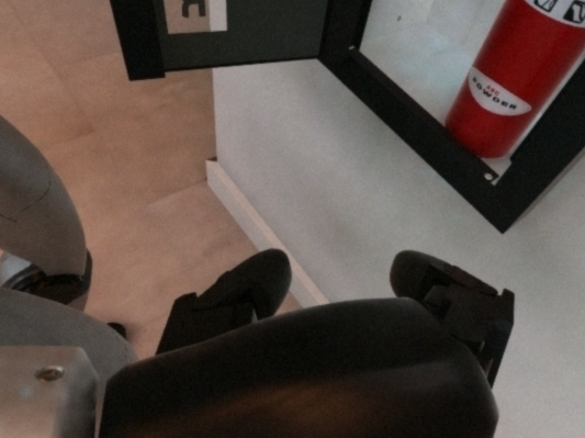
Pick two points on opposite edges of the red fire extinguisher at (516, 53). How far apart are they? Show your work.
Actual size ~ 7.4 cm
Opposite edges: (488, 32), (559, 85)
Size in the image = sqrt((559 - 488)**2 + (85 - 32)**2) = 89 px
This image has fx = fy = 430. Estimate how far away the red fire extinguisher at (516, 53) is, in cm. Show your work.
Distance = focal length * actual size / size in the image = 430 * 7.4 / 89 = 35.8 cm
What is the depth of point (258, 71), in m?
0.734
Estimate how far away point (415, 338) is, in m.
0.093
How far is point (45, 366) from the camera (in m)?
0.075
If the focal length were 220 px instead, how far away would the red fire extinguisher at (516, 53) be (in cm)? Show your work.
Distance = focal length * actual size / size in the image = 220 * 7.4 / 89 = 18.3 cm
